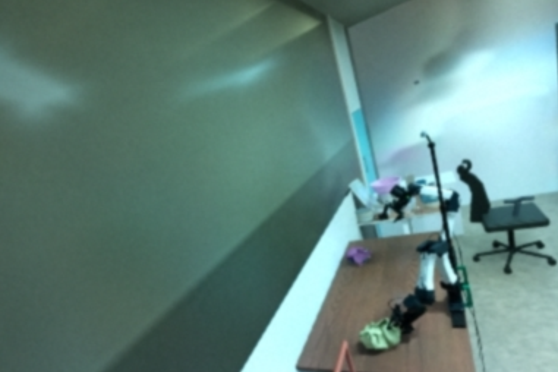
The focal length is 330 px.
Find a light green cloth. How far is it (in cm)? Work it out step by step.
Location: (378, 330)
Edge pixels: (360, 340), (399, 329)
Apparent size = √((399 - 360)² + (340 - 329)²) = 41 px
True size ≈ 19.5 cm
Distance = focal length · true size / apparent size = 330 · 19.5 / 41 = 157.0 cm
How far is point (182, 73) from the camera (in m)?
1.283
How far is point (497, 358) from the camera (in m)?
2.261
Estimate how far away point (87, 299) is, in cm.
82.8
